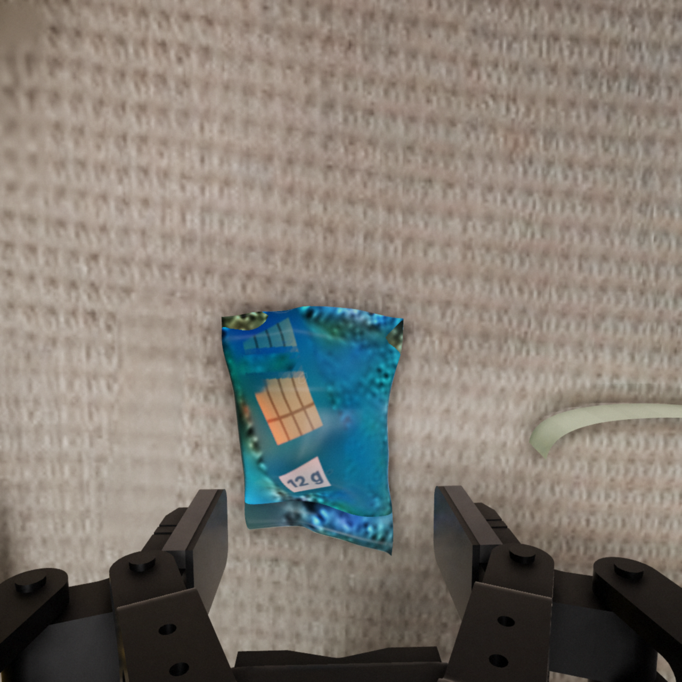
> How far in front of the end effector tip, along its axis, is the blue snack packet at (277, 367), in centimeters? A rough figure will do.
5 centimeters.
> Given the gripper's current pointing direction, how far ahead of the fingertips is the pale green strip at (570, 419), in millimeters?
51 millimeters.
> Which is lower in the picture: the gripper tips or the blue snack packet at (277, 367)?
The gripper tips.
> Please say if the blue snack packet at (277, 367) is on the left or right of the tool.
Left.
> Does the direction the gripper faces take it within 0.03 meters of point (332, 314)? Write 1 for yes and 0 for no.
0
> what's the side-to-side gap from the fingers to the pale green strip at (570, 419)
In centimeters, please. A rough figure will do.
Right: 9 centimeters.
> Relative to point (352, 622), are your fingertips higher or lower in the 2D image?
Higher.
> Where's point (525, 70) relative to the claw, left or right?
Right.
